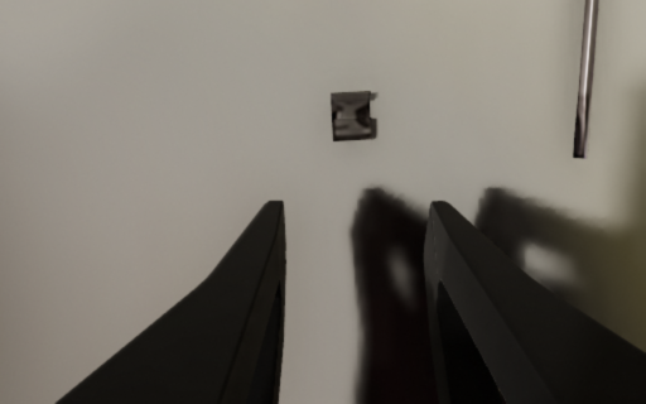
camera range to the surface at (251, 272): 3.3 inches
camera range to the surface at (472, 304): 3.4 inches
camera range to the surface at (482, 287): 3.2 inches
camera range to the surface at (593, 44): 5.9 inches
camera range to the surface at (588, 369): 2.5 inches
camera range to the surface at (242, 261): 3.5 inches
